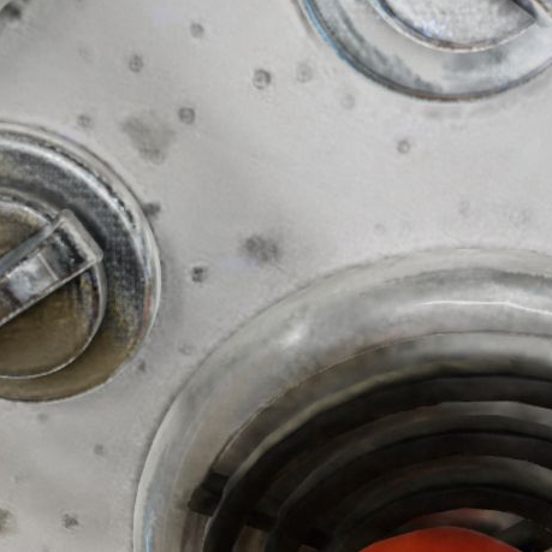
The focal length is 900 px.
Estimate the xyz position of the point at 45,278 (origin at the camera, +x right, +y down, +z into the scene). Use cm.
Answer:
(-3.8, 0.1, 14.9)

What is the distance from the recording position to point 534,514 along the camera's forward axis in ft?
0.538

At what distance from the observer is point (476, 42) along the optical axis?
14.1 cm

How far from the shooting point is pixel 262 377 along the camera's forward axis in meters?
0.162

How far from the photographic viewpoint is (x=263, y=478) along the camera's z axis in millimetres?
163

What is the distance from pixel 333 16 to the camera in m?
0.147

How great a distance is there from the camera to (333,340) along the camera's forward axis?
0.159 meters

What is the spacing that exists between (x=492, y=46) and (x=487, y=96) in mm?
10

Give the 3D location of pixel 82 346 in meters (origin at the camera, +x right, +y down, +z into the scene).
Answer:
(-0.035, 0.013, 0.162)

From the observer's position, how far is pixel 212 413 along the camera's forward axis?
16.5 cm

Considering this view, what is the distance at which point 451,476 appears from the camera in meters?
0.166

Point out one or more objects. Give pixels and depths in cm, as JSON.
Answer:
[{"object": "hob knob", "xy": [28, 271], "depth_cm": 14.9}]
